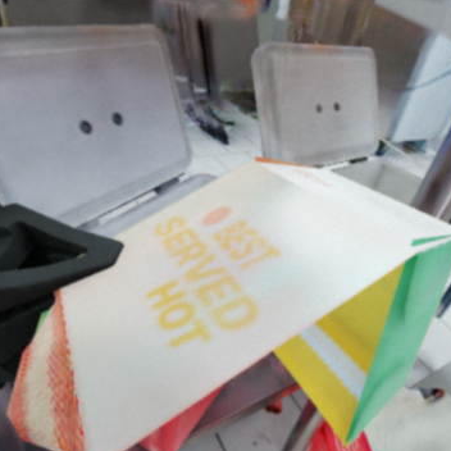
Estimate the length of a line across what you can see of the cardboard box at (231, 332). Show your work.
Real span ~ 13.9 cm
Edge pixels: (97, 272), (388, 402)
Apparent span = sqrt((388 - 97)**2 + (402 - 272)**2) = 319 px
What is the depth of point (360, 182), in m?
0.858
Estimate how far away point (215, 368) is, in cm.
9.9
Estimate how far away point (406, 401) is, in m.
0.569
